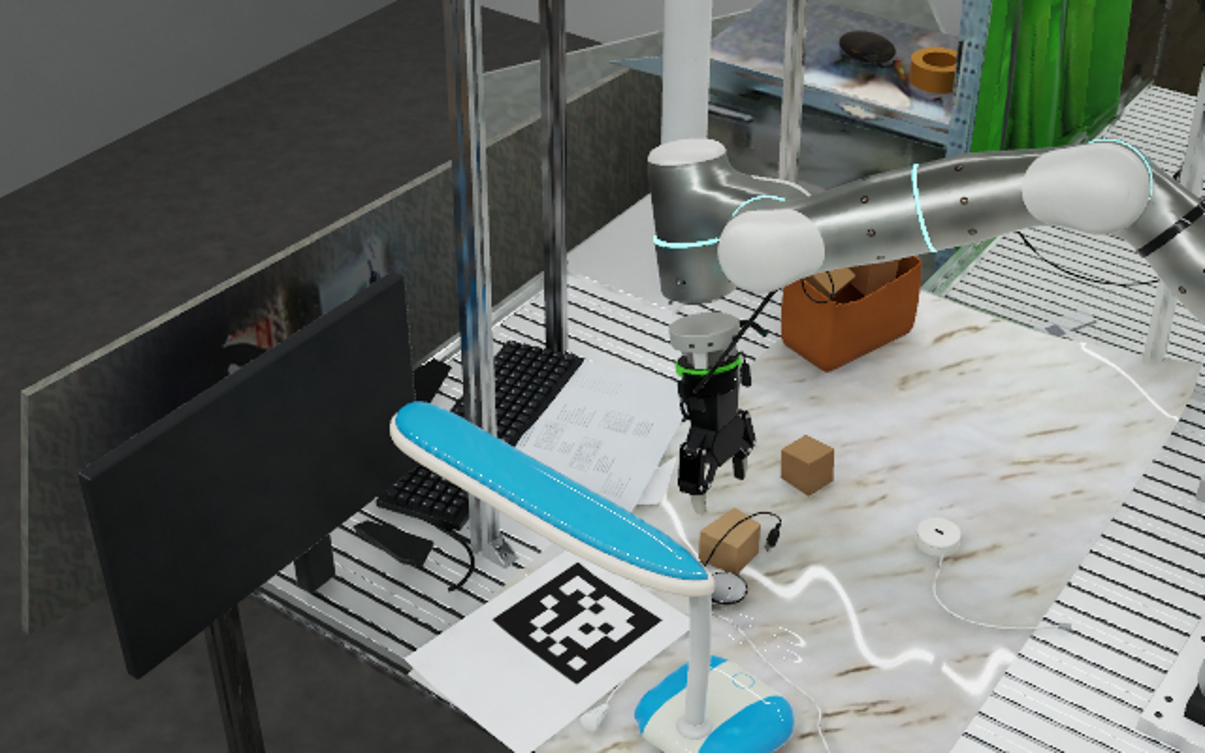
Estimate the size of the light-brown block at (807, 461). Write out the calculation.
Physical size ≈ 8.4 cm
Edges: (805, 494), (809, 437)
Apparent size = √((809 - 805)² + (494 - 437)²) = 57 px
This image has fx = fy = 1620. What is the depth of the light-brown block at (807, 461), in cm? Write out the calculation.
Depth = focal length × physical size / apparent size = 1620 × 8.4 / 57 = 238.7 cm
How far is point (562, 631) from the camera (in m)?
2.10
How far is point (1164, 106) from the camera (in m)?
3.40
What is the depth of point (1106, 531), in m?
2.26
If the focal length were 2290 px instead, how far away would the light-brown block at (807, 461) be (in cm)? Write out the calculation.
Depth = focal length × physical size / apparent size = 2290 × 8.4 / 57 = 337.5 cm
